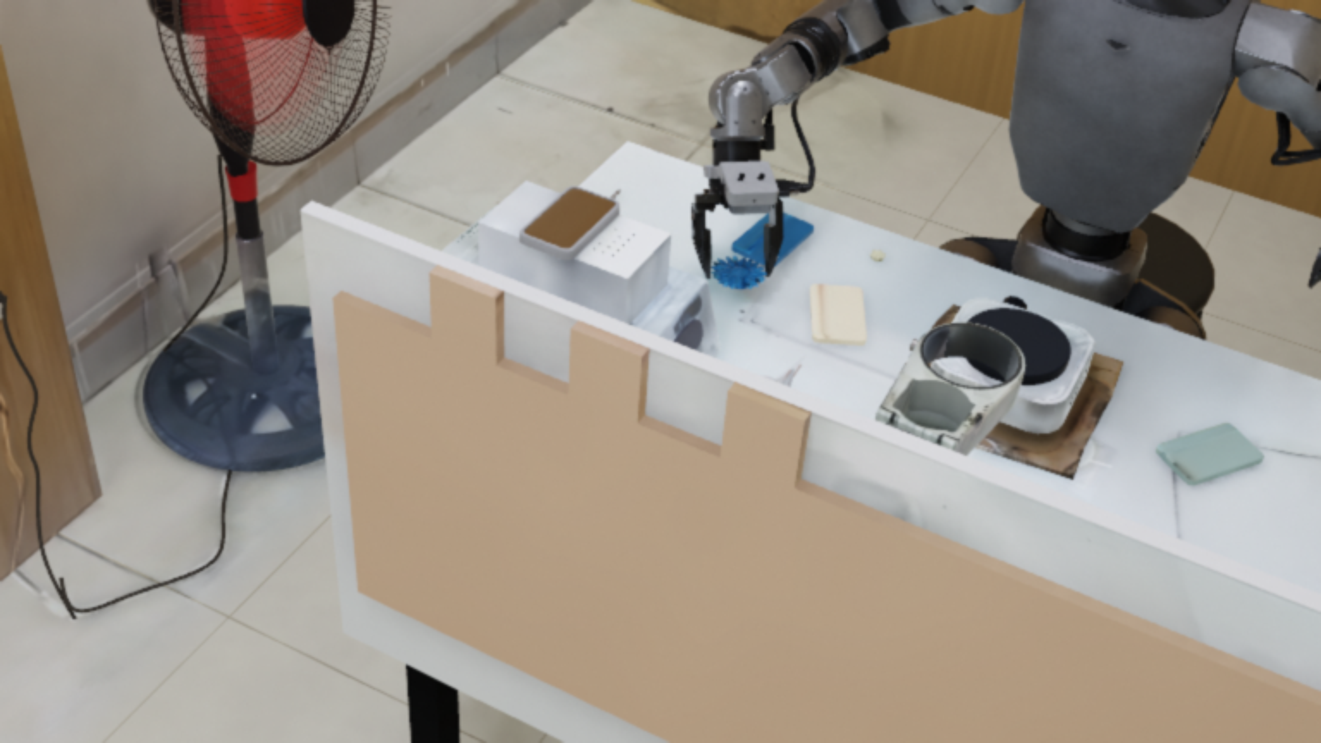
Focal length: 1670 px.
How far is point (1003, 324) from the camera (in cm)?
162.1
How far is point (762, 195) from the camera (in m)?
1.608
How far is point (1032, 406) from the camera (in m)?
1.554
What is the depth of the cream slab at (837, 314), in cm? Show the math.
Physical size: about 5.7 cm
Opposite edges: (810, 314), (865, 314)
Apparent size = 865 - 810 = 55 px
Depth = focal length * physical size / apparent size = 1670 * 5.7 / 55 = 173.1 cm
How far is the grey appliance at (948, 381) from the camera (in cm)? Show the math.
Physical size: about 9.0 cm
Opposite edges: (906, 360), (1007, 411)
Apparent size = sqrt((1007 - 906)^2 + (411 - 360)^2) = 113 px
Depth = focal length * physical size / apparent size = 1670 * 9.0 / 113 = 133.0 cm
